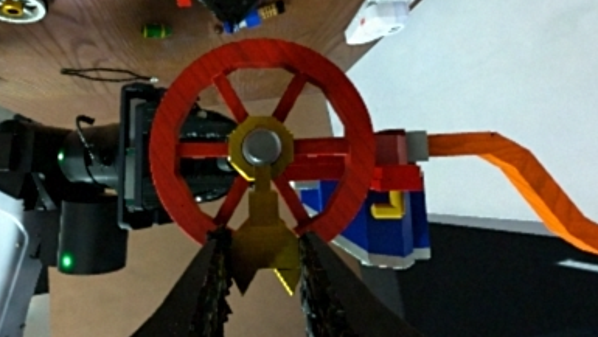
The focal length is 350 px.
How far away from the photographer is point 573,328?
0.530 m

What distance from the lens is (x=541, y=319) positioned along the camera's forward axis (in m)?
0.575

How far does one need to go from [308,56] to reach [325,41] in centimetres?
61.2

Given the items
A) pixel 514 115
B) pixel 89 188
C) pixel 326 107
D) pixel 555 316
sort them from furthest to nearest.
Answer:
1. pixel 326 107
2. pixel 555 316
3. pixel 514 115
4. pixel 89 188

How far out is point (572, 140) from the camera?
1.393 ft

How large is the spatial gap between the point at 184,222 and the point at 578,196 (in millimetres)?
464

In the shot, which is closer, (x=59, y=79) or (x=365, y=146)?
(x=365, y=146)

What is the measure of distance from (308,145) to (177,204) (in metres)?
0.046

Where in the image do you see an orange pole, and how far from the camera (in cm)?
[516,163], 19.7 cm

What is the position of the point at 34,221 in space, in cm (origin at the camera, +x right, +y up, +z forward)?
(-24.7, -4.9, 29.4)

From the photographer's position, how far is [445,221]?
0.741m

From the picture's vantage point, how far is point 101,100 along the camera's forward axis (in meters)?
0.758

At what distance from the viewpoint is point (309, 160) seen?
0.490ft

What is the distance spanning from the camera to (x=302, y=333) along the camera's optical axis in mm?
1016

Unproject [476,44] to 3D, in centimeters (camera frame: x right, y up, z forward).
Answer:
(23.5, 17.4, 51.2)

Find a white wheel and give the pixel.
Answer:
(11, 0)

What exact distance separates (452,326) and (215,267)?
82.2 centimetres

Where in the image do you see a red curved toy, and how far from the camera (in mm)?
(396,176), 137 mm

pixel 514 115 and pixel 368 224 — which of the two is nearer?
pixel 368 224

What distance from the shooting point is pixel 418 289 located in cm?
88.4

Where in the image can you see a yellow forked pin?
(264,225)

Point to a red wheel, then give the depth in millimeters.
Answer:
(358, 132), 114 millimeters
